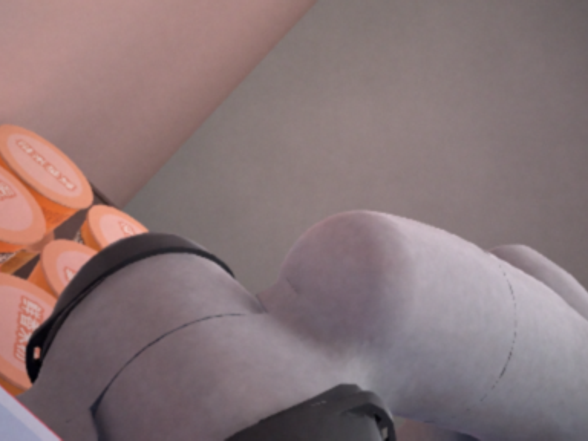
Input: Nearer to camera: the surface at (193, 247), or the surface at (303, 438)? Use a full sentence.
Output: The surface at (193, 247) and the surface at (303, 438) differ in depth, and the closer of them is the surface at (303, 438).
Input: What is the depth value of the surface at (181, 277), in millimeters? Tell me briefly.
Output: The depth of the surface at (181, 277) is 380mm.
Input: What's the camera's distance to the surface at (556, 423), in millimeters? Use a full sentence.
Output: The z-distance from the camera to the surface at (556, 423) is 459mm.
